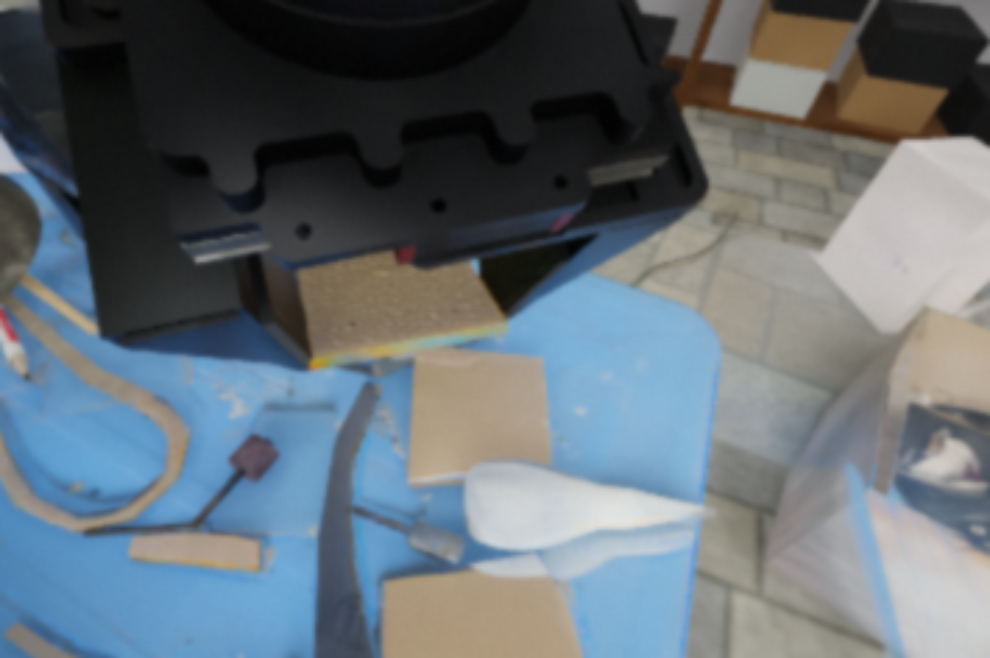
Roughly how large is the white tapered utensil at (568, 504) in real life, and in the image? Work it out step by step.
Physical size ≈ 7.8 cm
Edges: (462, 504), (668, 504)
Size in pixels = 668 − 462 = 206 px
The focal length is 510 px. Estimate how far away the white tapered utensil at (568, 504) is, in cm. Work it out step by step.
Depth = focal length × physical size / size in pixels = 510 × 7.8 / 206 = 19.3 cm
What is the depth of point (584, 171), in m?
0.081
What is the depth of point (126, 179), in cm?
8.8
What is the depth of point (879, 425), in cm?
58.9
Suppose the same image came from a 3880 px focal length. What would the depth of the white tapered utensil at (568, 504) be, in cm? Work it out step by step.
Depth = focal length × physical size / size in pixels = 3880 × 7.8 / 206 = 146.9 cm
